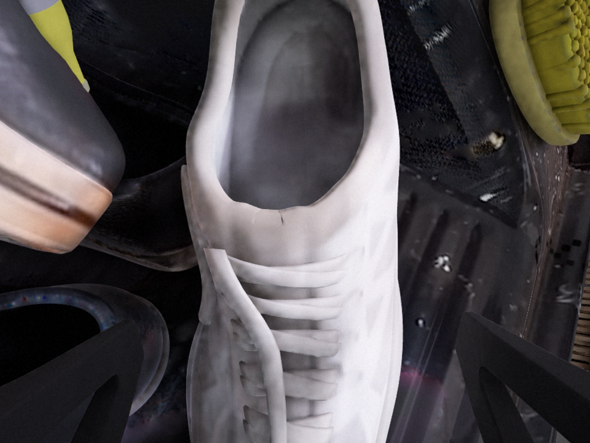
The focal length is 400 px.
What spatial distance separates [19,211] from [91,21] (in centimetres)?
21.0

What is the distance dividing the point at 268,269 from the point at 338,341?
45mm

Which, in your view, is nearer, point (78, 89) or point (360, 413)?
point (78, 89)

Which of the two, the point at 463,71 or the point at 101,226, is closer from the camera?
the point at 101,226

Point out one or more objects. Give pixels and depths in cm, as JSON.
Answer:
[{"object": "yellow scrub brush", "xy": [542, 53], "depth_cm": 20.4}]

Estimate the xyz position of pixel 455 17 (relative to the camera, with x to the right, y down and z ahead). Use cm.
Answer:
(8.2, -10.3, 19.9)

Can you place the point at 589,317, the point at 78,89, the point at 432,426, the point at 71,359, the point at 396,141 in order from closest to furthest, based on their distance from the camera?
the point at 71,359 → the point at 78,89 → the point at 396,141 → the point at 432,426 → the point at 589,317

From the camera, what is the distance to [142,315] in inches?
6.15

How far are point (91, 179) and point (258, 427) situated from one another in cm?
9.6

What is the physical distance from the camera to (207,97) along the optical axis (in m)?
0.143

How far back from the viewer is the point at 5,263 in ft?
0.692

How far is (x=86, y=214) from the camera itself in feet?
0.371

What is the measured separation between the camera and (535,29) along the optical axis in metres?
0.199

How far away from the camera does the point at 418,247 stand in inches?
9.69

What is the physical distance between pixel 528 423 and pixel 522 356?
193 millimetres

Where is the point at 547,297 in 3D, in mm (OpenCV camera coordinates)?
(169, 51, 261)

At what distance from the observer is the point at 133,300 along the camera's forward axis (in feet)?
0.522

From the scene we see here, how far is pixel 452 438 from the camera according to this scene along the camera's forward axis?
210 mm
